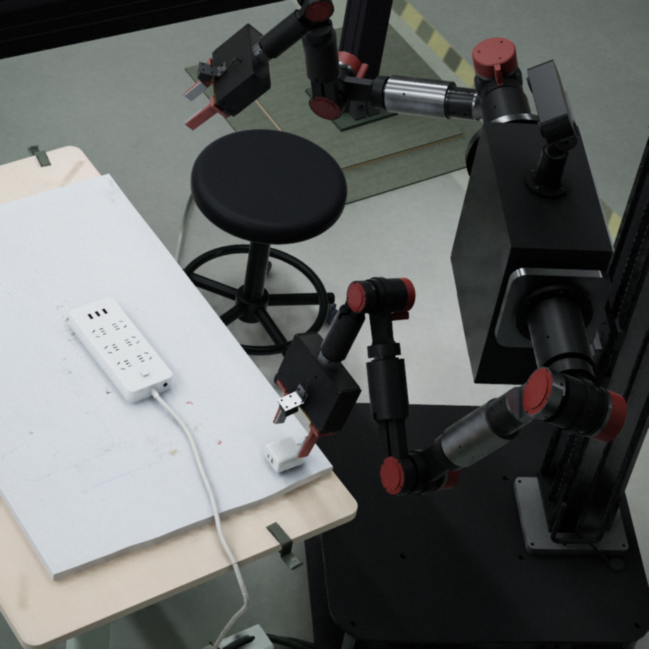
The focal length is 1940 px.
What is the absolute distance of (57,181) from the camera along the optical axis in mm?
3606

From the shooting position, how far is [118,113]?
15.552 feet

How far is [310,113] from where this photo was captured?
4809 millimetres

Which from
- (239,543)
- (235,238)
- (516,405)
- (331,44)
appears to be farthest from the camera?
(235,238)

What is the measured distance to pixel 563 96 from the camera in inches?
112.17

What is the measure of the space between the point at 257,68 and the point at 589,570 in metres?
1.091

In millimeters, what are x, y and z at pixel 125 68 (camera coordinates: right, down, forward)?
(-499, -643, 4866)

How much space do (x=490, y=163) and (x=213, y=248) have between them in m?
1.519

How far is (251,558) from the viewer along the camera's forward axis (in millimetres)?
3052

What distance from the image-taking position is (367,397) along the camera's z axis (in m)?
4.179

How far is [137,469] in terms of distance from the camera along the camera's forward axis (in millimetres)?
3116

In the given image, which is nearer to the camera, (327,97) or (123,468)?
(123,468)

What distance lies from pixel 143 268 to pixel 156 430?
1.260ft

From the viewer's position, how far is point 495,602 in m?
3.429

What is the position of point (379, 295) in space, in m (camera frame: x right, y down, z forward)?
(0.085, -0.045, 2.963)

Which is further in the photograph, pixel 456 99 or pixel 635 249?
pixel 456 99

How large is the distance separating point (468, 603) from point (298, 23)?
105.7 centimetres
